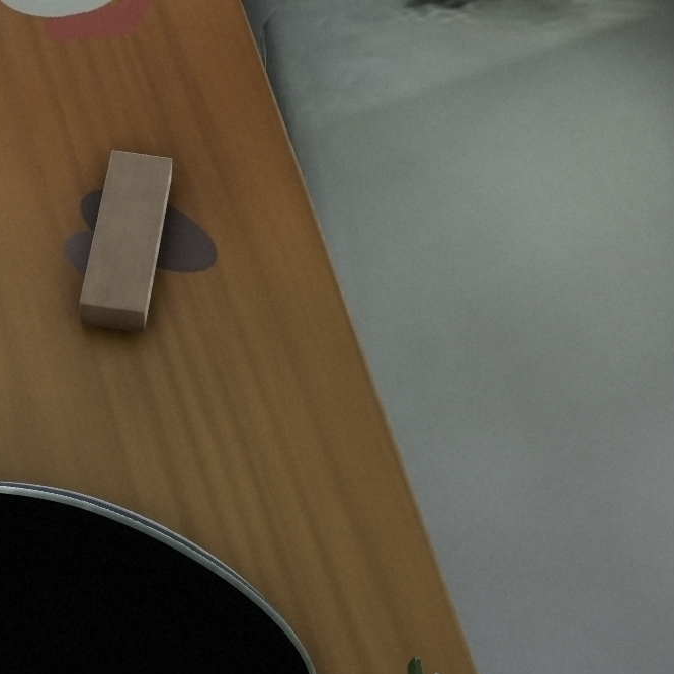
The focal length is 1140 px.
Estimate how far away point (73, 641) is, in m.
0.38
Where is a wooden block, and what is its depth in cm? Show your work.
Pixel: (134, 189)
Opposite edges: (94, 234), (159, 246)
Span in pixels = √((159 − 94)² + (246 − 234)²) = 66 px
Physical span ≈ 2.6 cm
Depth = focal length × physical span ÷ span in pixels = 1140 × 2.6 ÷ 66 = 44.9 cm
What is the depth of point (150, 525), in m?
0.35
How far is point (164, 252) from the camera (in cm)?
46.1
